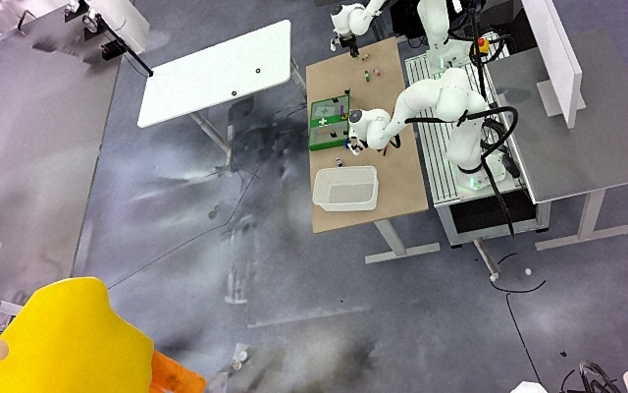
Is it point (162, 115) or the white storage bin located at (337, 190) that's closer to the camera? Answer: the white storage bin located at (337, 190)
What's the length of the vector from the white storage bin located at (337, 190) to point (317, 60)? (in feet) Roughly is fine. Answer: approx. 7 feet
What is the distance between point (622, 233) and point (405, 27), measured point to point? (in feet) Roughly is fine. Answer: approx. 8 feet
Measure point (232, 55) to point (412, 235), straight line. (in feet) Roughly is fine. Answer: approx. 6 feet
